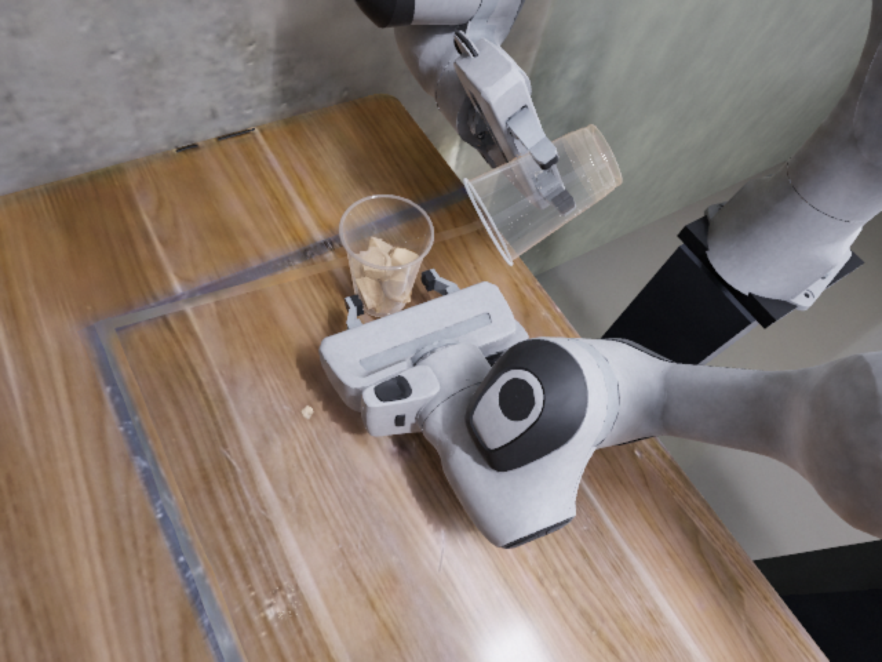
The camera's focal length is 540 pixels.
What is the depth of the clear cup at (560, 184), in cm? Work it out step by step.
Physical span ~ 12.5 cm
Edge pixels: (482, 224), (614, 158)
Span in the image = sqrt((614 - 482)**2 + (224 - 158)**2) = 148 px
Distance from the camera = focal length * physical span / span in the image = 540 * 12.5 / 148 = 45.6 cm
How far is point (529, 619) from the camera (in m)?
0.497
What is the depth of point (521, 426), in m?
0.393
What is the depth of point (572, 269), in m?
1.821
